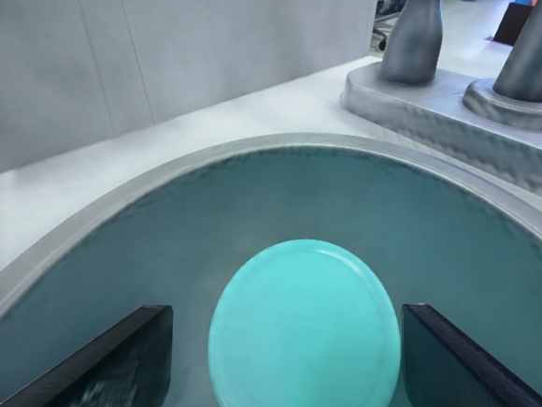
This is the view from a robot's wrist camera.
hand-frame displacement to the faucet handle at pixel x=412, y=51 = Right: 2.3 in, then up: 4.1 in, then forward: 1.7 in
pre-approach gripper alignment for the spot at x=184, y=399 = Left: 1.5 in, then down: 1.4 in
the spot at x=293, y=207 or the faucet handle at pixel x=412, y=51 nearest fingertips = The spot at x=293, y=207
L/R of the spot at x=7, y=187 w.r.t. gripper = Left
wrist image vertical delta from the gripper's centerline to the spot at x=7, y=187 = Up: 1.6 in
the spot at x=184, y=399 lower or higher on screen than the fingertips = Lower
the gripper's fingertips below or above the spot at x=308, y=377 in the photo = Above
